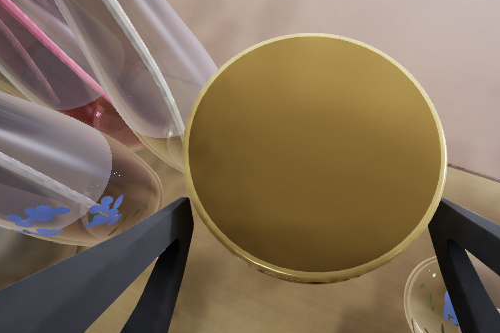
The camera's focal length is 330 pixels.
### The spot at (224, 270): lateral and vertical shift needed to align the TCP? Give it in mm. Answer in a sentence.
Move the gripper 60 mm left and 128 mm down.

### How far forward, along the gripper's axis, is the spot at (224, 270) from the tips of the jaws? Give it in mm. Tell me briefly.
80 mm forward.

